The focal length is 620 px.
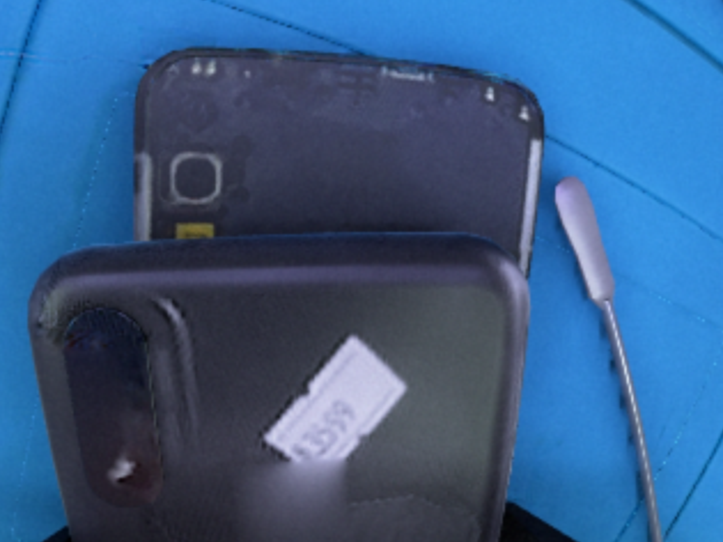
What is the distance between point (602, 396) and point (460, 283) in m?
0.074

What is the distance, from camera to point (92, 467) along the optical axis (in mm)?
83

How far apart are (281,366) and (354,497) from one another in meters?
0.025

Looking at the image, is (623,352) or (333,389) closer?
(333,389)

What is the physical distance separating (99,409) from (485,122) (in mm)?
79

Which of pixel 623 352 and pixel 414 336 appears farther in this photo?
pixel 623 352

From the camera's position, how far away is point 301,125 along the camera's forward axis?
9.9 centimetres

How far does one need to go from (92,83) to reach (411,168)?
0.190ft

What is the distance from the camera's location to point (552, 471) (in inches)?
5.55

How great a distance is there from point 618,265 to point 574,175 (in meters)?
0.024

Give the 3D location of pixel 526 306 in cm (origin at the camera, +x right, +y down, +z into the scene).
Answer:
(2.5, 0.5, 9.0)

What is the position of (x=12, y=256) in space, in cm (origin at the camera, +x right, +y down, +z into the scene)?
(-6.4, -0.4, 10.1)

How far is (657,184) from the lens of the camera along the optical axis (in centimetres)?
12.9

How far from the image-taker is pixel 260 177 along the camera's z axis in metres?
0.100

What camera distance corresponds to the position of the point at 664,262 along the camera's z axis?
5.31 inches

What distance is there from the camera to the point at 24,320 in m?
0.104

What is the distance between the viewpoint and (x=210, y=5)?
0.331 feet

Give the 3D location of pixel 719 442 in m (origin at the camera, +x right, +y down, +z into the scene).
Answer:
(0.105, 0.045, 0.154)

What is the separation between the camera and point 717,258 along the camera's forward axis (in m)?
0.139
